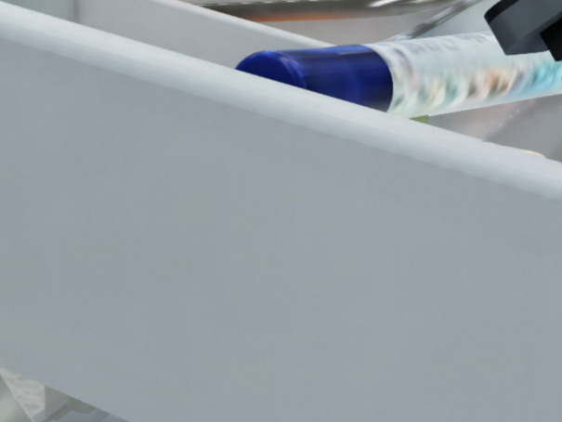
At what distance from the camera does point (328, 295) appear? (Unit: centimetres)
36.5
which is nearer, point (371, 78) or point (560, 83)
point (371, 78)
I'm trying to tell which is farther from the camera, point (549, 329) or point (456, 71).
point (456, 71)
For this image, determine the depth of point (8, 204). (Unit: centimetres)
39.3
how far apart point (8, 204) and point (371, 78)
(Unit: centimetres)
6.1
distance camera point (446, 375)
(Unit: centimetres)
35.9
